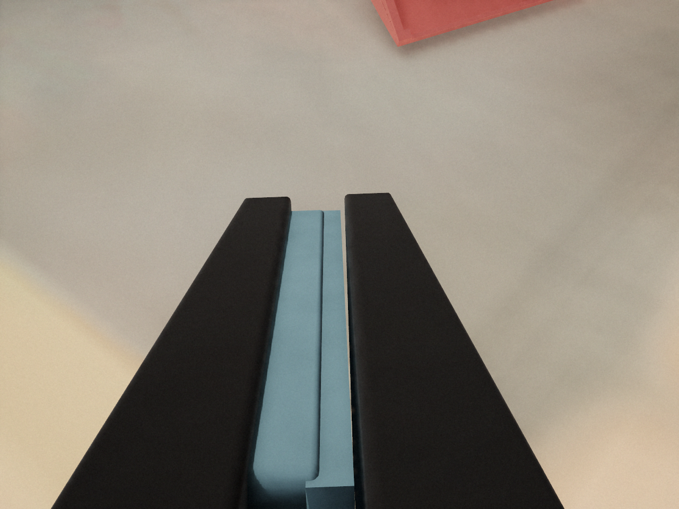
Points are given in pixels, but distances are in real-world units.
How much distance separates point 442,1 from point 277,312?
0.16 m

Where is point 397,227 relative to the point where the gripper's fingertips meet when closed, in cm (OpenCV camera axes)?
(0.6, -1.1, -1.4)

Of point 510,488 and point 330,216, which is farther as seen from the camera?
point 330,216

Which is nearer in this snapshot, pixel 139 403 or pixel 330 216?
pixel 139 403

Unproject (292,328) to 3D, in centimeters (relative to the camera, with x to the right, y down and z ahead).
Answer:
(-0.3, 0.4, 4.3)

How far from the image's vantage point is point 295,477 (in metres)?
0.03

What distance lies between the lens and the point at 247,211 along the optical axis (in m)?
0.06

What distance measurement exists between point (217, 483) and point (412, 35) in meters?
0.17

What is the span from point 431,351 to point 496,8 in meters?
0.17

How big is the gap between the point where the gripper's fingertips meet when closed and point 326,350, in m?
0.03

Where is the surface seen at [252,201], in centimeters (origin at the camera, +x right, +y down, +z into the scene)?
(-0.8, -0.5, 6.5)

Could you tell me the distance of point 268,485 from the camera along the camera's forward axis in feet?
0.10

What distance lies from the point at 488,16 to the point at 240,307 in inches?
6.36

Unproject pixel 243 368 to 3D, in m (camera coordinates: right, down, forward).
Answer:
(-0.005, 0.006, 0.037)

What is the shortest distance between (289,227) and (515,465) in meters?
0.04

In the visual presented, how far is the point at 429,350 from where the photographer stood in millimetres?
38

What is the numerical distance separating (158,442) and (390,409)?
0.033 feet

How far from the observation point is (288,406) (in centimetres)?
3.5

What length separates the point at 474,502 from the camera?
0.089 ft

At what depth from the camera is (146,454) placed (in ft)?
0.10

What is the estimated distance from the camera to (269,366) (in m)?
0.04

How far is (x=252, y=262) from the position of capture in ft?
0.17
